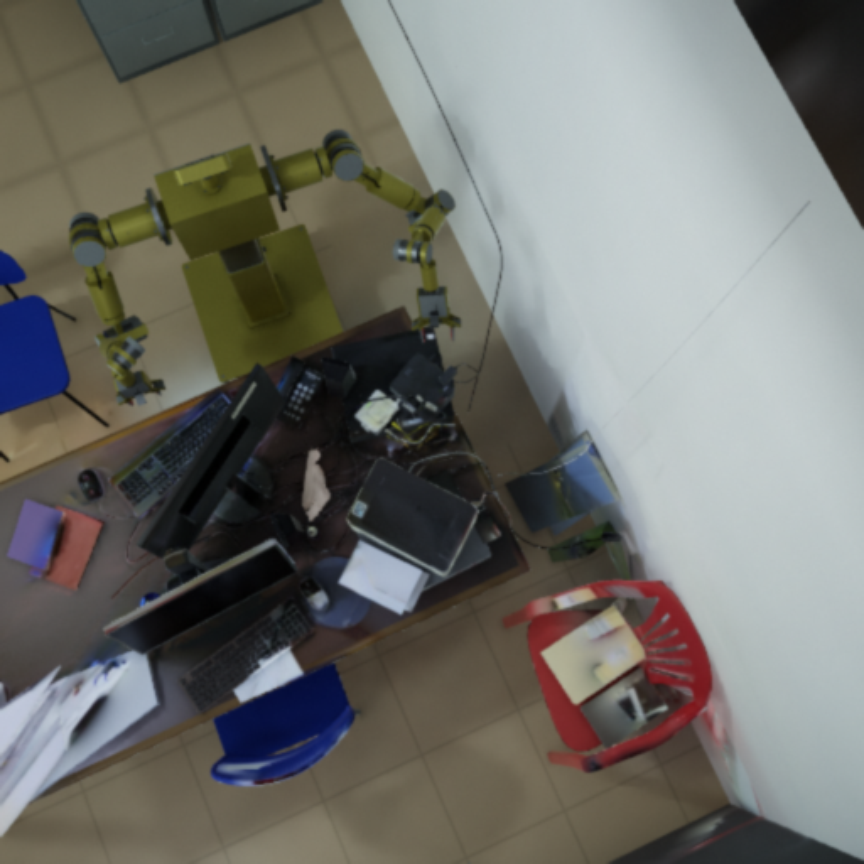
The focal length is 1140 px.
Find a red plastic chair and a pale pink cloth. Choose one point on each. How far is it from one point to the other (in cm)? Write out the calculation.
Red plastic chair: at (598, 674), depth ≈ 384.6 cm
Pale pink cloth: at (314, 502), depth ≈ 368.6 cm
Difference across the image ≈ 111.2 cm
Depth difference = 384.6 - 368.6 = 16.0 cm
Total distance = sqrt(difference across the image^2 + depth difference^2) = sqrt(111.2^2 + 16.0^2) = 112.3 cm
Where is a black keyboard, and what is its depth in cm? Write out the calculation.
Position in the image: (208, 687)
Edges: (187, 698), (303, 613)
Apparent span = sqrt((303 - 187)^2 + (698 - 613)^2) = 144 px
True span ≈ 44.2 cm
Depth = focal length * true span / apparent span = 1140 * 44.2 / 144 = 349.9 cm
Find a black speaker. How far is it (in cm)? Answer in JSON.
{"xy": [343, 383], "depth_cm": 355.5}
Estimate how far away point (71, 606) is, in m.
3.635
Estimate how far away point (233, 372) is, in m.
4.283
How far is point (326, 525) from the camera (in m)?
3.692
